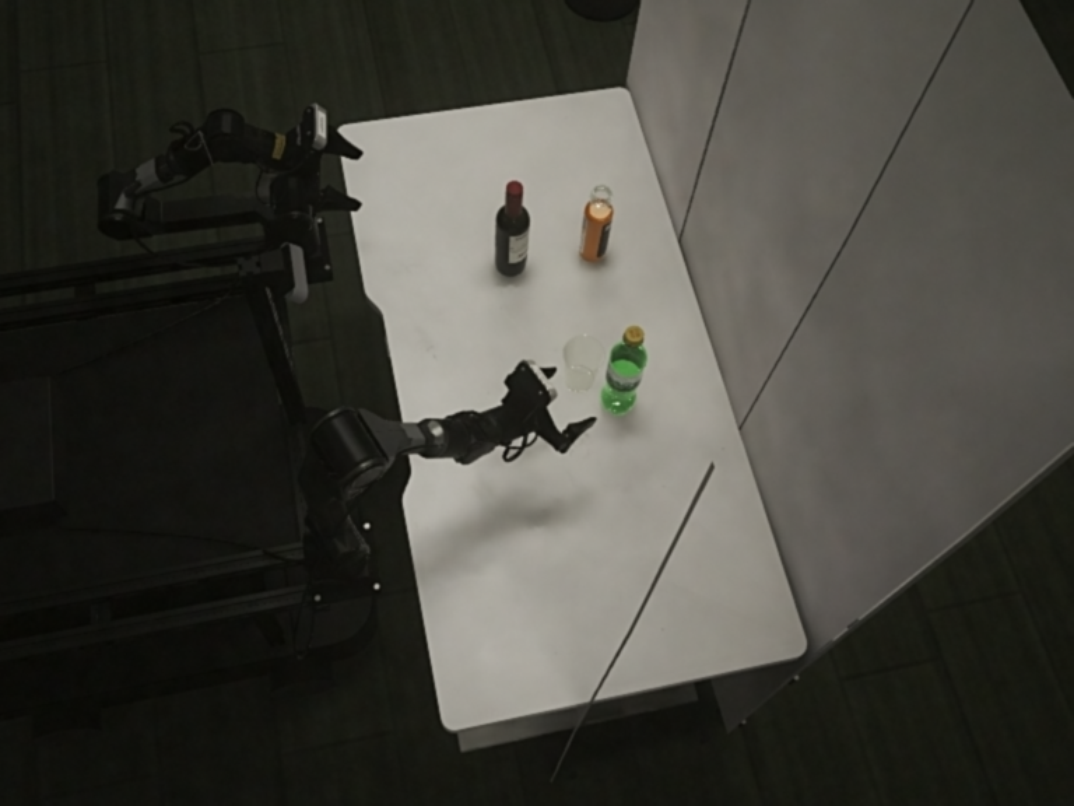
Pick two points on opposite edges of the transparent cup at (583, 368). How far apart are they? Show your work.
Physical size ≈ 10.3 cm
Edges: (583, 334), (583, 391)
Apparent size = 391 - 334 = 57 px
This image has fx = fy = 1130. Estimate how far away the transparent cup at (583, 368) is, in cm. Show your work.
Distance from the camera = focal length · physical size / apparent size = 1130 · 10.3 / 57 = 204.2 cm
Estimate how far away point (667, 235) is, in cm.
215.4
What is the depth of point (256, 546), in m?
1.851
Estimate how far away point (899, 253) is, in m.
1.310
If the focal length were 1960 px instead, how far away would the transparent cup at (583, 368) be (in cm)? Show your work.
Distance from the camera = focal length · physical size / apparent size = 1960 · 10.3 / 57 = 354.2 cm
